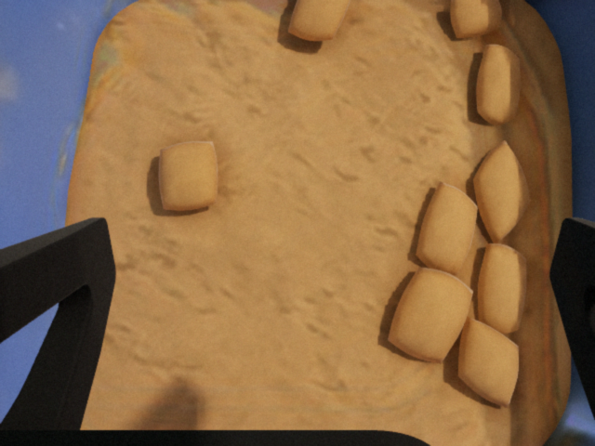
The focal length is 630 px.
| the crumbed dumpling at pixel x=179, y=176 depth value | 25.6 centimeters |
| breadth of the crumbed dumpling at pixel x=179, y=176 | 2.4 centimeters |
